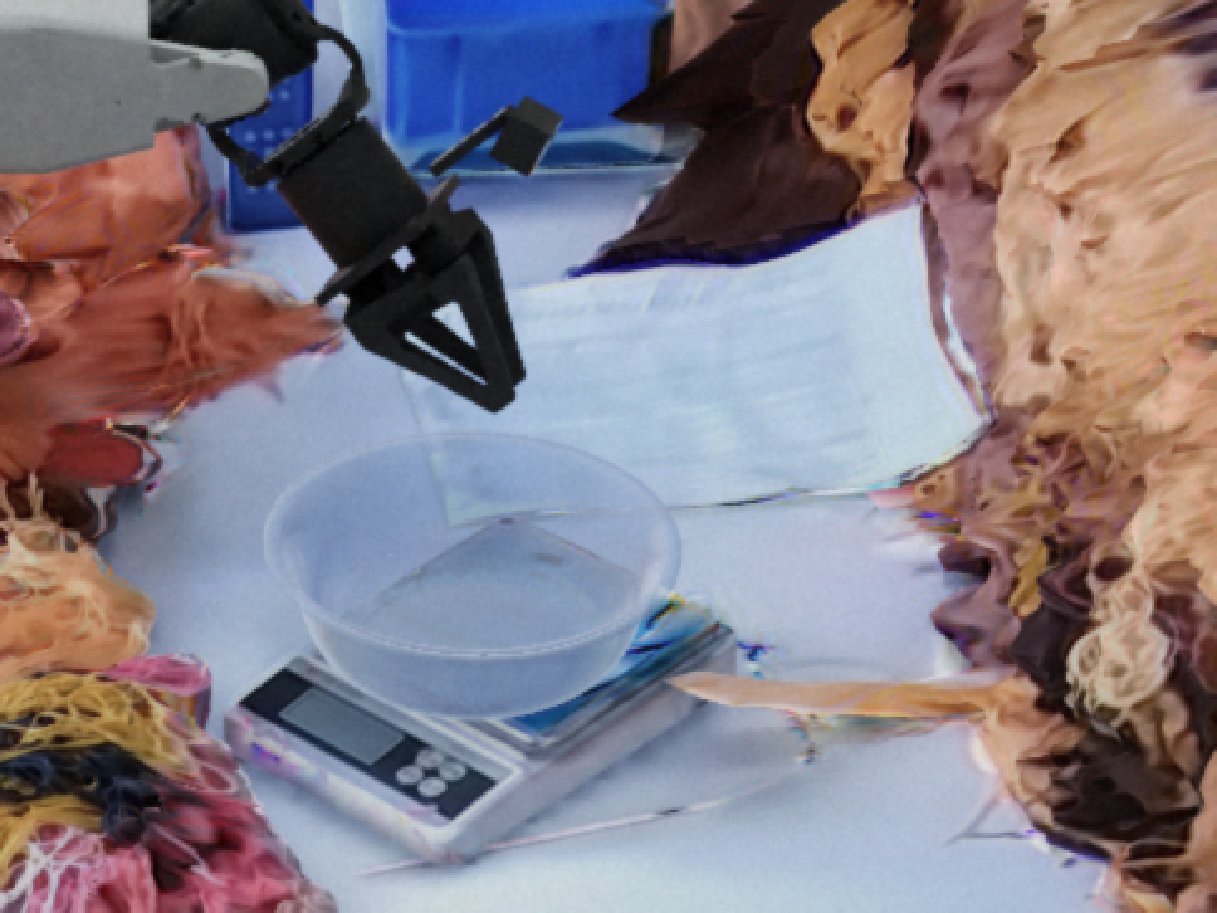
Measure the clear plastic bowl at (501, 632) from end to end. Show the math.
True span ~ 19.5 cm
Opposite edges: (271, 574), (678, 574)
Apparent span = 678 - 271 = 407 px
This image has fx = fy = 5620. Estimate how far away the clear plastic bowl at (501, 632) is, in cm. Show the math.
Depth = focal length * true span / apparent span = 5620 * 19.5 / 407 = 269.3 cm
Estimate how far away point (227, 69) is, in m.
2.725
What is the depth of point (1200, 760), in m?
2.674
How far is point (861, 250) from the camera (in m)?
3.090
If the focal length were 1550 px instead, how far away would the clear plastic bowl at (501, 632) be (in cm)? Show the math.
Depth = focal length * true span / apparent span = 1550 * 19.5 / 407 = 74.3 cm
